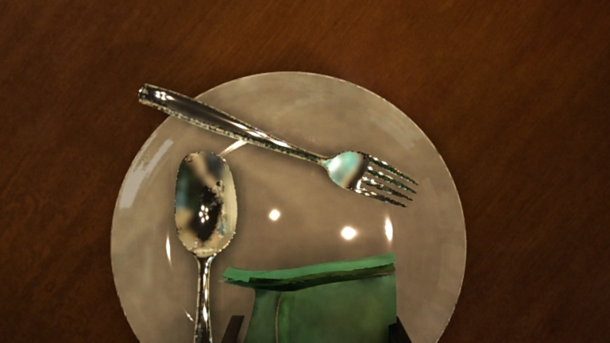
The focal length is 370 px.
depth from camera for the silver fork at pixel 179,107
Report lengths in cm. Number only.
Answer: 21.7
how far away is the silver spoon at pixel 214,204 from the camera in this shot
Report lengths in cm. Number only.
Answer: 24.7
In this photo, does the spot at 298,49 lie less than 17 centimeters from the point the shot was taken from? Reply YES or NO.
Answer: NO
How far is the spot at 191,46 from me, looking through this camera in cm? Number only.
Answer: 24.8
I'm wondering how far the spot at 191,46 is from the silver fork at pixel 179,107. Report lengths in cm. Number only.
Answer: 5.6
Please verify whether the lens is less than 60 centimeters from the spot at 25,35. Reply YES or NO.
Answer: YES
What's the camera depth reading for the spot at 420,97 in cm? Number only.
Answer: 25.1
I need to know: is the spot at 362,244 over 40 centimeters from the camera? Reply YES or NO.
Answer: NO
